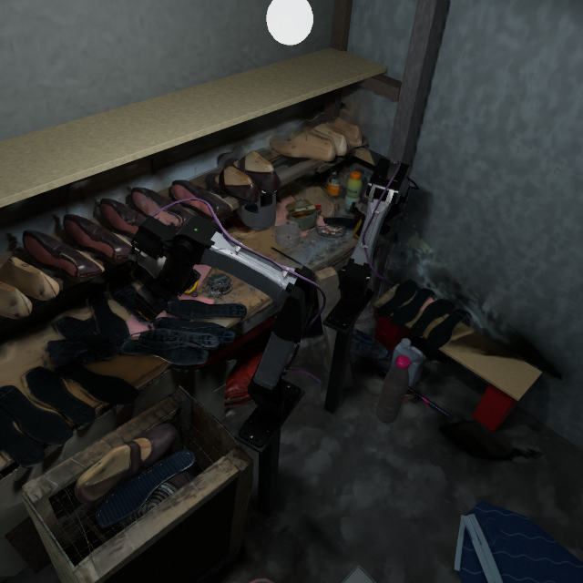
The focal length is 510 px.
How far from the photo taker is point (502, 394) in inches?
71.15

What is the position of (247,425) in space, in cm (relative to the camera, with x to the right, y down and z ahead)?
(-10.9, 33.1, 125.1)

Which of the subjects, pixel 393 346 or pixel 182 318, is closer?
pixel 182 318

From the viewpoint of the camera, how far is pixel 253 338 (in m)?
2.201

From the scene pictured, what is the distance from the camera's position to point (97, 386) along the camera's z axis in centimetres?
133.3

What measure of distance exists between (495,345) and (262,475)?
96.9cm

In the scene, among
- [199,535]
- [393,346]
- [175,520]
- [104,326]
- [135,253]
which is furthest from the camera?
[393,346]

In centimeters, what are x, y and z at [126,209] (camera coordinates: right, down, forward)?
(-44.9, -22.4, 138.0)

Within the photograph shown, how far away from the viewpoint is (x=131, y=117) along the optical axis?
135.1 cm

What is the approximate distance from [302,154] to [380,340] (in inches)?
34.39

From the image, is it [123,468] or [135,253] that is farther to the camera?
[123,468]

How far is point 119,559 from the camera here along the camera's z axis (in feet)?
3.540

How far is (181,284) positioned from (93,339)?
0.528 metres

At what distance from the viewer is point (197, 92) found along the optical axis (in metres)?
1.490

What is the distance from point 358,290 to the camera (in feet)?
5.008

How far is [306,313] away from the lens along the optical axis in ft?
3.339

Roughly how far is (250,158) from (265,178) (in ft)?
0.305
